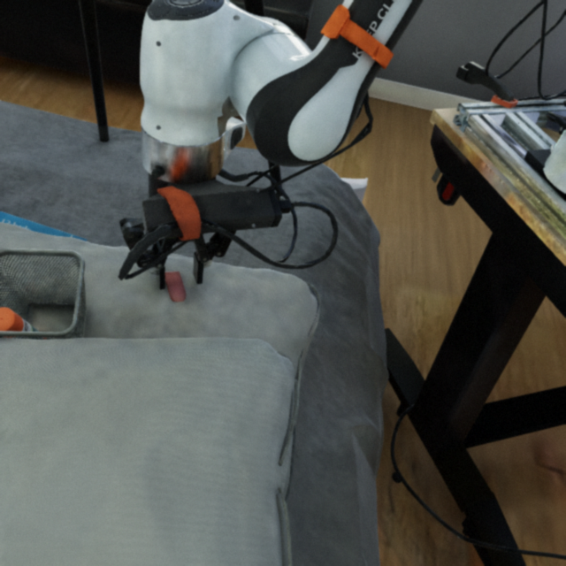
I want to know how far pixel (149, 114) is from the camera.
=> Roughly 26.8 inches.
Could you estimate how far pixel (61, 485) is from the camera?
=> Roughly 22.2 inches.
How far back from the lens is the gray pen holder near (44, 313)?
=> Roughly 32.0 inches.
